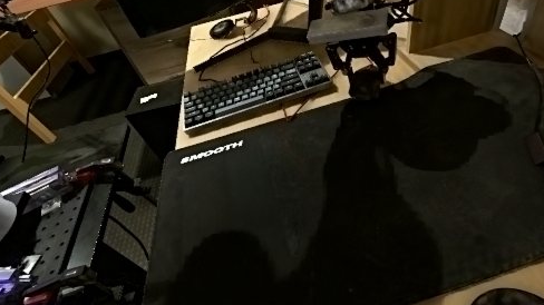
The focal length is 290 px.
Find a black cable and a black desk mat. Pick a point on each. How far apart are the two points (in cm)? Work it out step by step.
Black cable: pixel (540, 147), depth ≈ 42.7 cm
Black desk mat: pixel (379, 179), depth ≈ 47.5 cm
Offset across the image ≈ 23.5 cm
Depth offset = 47.5 - 42.7 = 4.8 cm
Total distance = √(offset across the image² + depth offset²) = √(23.5² + 4.8²) = 24.0 cm
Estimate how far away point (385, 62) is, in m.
0.575
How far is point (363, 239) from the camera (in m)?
0.408
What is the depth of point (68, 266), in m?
0.494
